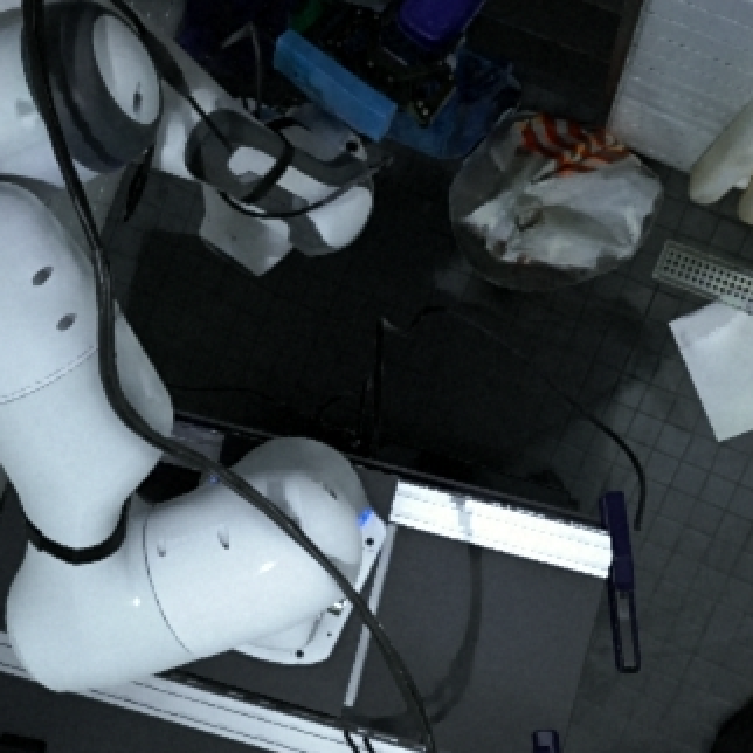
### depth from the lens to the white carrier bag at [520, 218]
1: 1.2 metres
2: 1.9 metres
2

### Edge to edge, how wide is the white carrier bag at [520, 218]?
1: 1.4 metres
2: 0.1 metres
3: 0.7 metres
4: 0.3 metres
4

